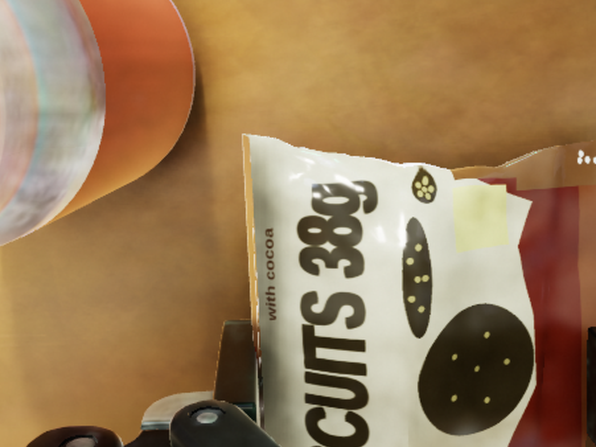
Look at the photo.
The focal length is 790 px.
[request] Camera-wise, pixel (184, 131) or pixel (341, 368), which is closer?
[1] pixel (184, 131)
[2] pixel (341, 368)
[reply] [2] pixel (341, 368)
[request] Check if pixel (432, 439) is closer to camera than pixel (115, 265).
[1] Yes
[2] No
[reply] [1] Yes
[request] Depth of pixel (220, 189) from the viewer?
[1] 18.3 cm
[2] 7.9 cm
[3] 27.9 cm
[4] 12.0 cm
[reply] [1] 18.3 cm
[request] how far is pixel (184, 131) from pixel (115, 265) in real life
[1] 2.3 cm
[2] 3.7 cm
[reply] [2] 3.7 cm
[request] Checking: how far is pixel (331, 28) from my camera right now?
[1] 36.1 cm
[2] 17.1 cm
[reply] [2] 17.1 cm
[request] 30 cm: is pixel (272, 68) farther than that from the camera?
[1] Yes
[2] No
[reply] [2] No
[request] Work out how far pixel (272, 68) is from pixel (331, 28). (Unit: cm)
[reply] 1.5 cm
